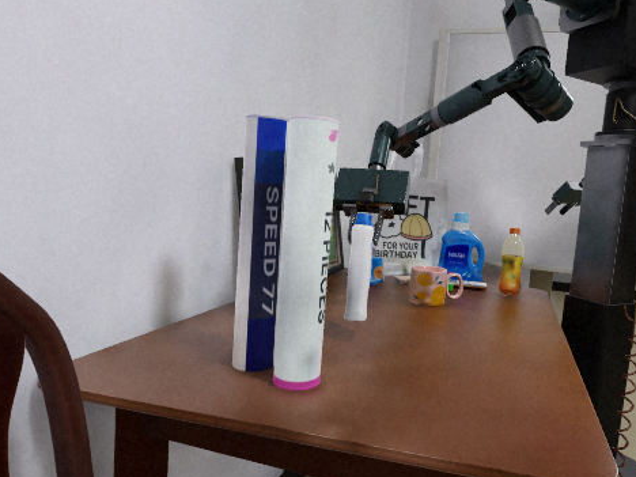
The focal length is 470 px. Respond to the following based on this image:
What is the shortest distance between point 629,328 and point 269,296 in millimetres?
1018

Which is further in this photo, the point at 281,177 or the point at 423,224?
the point at 423,224

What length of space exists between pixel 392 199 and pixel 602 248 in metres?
0.639

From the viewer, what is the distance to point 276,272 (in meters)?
0.756

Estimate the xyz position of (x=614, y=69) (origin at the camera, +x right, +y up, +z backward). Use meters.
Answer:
(0.721, 0.411, -1.079)

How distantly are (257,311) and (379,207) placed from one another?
0.342 metres

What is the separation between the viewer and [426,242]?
5.413 feet

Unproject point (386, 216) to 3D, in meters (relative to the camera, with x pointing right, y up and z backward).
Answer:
(0.141, 0.044, -0.961)

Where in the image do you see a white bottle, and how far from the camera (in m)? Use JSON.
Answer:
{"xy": [363, 246], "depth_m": 0.889}

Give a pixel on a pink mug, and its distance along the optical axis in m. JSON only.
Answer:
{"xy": [431, 281], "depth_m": 1.210}

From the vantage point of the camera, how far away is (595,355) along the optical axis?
115.9 cm

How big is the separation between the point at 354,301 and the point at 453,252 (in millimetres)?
777

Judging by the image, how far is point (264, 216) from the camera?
73.3 centimetres

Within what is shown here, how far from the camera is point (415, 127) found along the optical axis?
1011mm

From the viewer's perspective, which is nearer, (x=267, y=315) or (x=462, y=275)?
(x=267, y=315)

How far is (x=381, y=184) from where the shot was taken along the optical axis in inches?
38.08

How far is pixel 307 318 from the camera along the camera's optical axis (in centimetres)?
67.8

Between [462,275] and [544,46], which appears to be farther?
[462,275]

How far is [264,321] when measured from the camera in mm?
751
